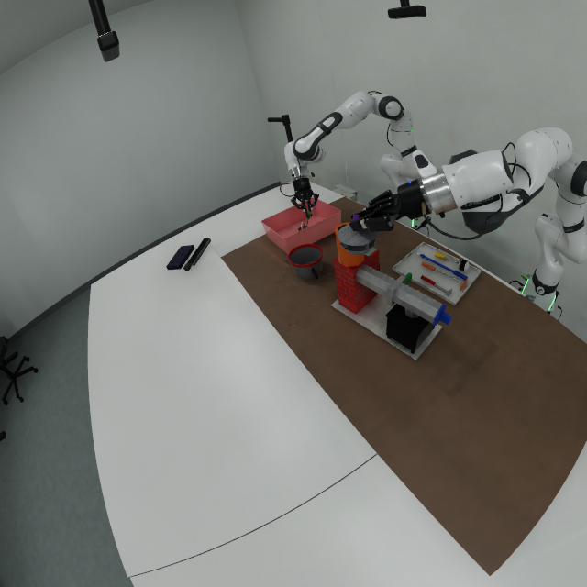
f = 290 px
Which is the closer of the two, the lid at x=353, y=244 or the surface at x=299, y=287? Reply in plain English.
The lid at x=353, y=244 is closest.
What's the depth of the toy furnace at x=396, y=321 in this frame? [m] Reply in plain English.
Roughly 0.788 m from the viewpoint.
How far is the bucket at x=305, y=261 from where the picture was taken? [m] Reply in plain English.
I'd say 1.244 m.
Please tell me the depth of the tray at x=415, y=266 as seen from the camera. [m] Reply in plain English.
Close to 1.093 m.
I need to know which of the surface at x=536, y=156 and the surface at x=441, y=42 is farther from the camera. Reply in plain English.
That's the surface at x=441, y=42.
